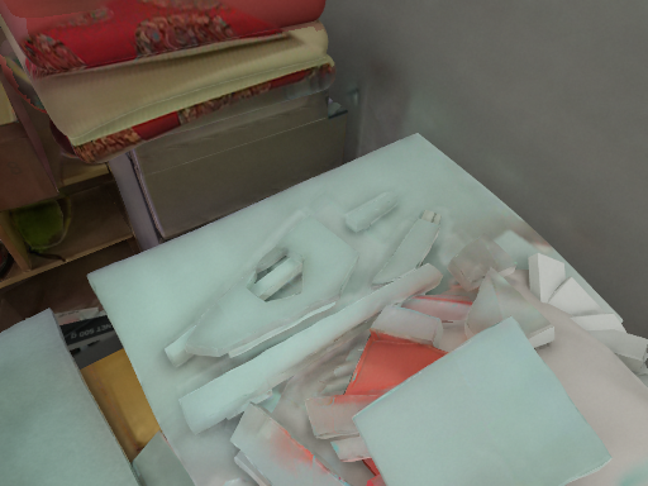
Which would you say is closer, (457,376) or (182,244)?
(457,376)

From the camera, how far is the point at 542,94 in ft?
2.009

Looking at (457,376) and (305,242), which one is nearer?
(457,376)

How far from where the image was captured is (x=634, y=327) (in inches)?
25.12

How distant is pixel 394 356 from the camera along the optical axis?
36.3 cm

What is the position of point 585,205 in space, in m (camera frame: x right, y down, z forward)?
(0.389, -0.056, 0.626)

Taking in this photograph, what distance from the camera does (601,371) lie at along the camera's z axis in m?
0.326

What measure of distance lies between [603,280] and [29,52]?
2.660 feet

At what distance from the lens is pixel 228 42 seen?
0.551 metres

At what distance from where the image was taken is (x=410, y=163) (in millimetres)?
613

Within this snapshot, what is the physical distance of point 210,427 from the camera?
1.193ft

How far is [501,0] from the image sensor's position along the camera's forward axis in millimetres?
606

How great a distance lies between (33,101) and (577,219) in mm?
1185

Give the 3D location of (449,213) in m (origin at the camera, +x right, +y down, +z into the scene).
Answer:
(0.168, -0.040, 0.560)

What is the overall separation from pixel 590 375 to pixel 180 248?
0.412 m

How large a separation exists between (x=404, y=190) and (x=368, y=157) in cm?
7.7
